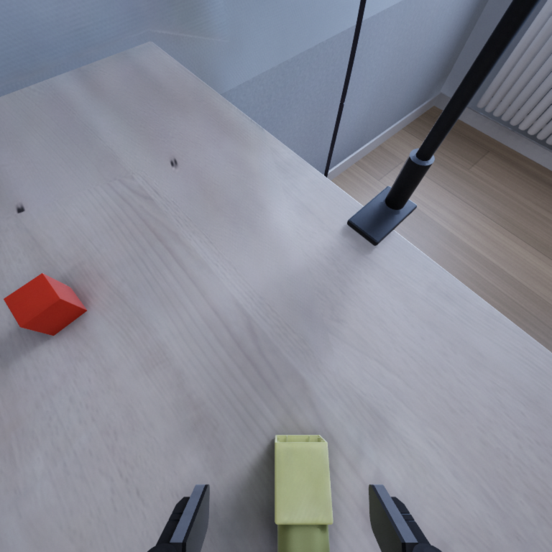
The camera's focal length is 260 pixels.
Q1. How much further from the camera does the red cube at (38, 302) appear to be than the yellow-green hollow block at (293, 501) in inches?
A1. 2.0

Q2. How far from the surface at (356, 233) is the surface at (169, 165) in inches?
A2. 8.4

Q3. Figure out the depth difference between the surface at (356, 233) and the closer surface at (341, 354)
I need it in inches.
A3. 1.8

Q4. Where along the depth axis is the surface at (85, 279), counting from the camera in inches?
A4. 9.1

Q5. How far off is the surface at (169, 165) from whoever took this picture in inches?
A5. 11.3

